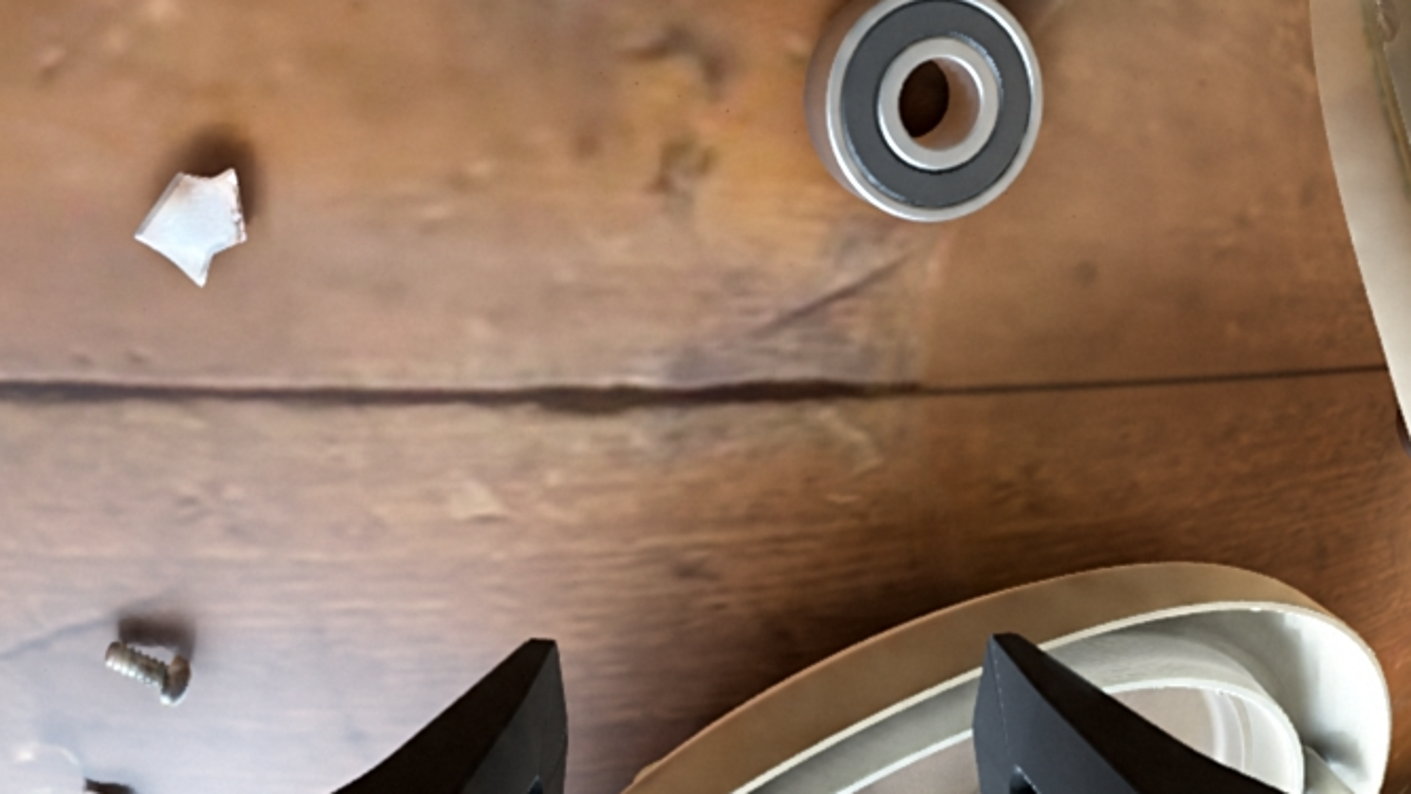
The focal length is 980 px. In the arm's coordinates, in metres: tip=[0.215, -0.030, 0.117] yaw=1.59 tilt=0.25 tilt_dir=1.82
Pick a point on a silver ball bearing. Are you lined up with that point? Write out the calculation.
Silver ball bearing: at (970, 51)
Where the gripper would land: (679, 475)
Offset right in the image ≈ 0.038 m
Offset up in the image ≈ 0.061 m
Image right, in the arm's axes = (cos(yaw), sin(yaw)) = (cos(1.59), sin(1.59)) = (-0.019, 1.000)
Image up, in the arm's axes = (-sin(yaw), cos(yaw)) = (-1.000, -0.019)
Move = offset right × image right + offset up × image up = 0.038 × (-0.019, 1.000) + 0.061 × (-1.000, -0.019) = (-0.062, 0.037) m
New position = tip + move = (0.215, -0.030) + (-0.062, 0.037) = (0.153, 0.007) m
Distance to move = √((-0.062)² + 0.037²) = 0.072 m
Lined up (within 0.02 m)? 0.072 ≥ 0.02, so no
